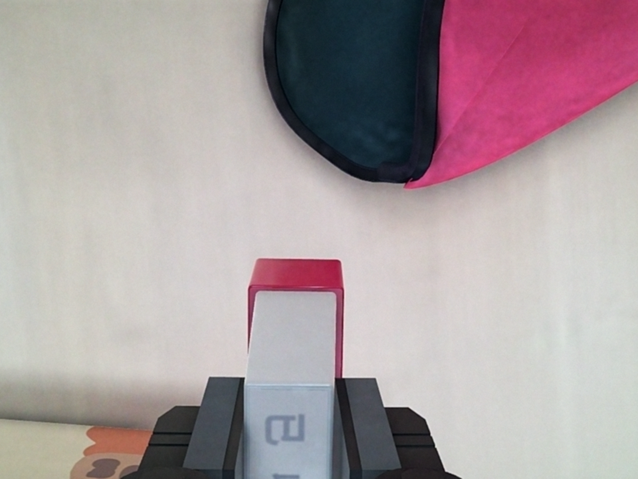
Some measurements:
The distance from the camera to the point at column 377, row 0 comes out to 12 in.
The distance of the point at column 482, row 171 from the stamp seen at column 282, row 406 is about 7 in.
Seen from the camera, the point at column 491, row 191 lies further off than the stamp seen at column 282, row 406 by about 7 in.
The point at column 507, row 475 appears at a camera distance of 13 in.
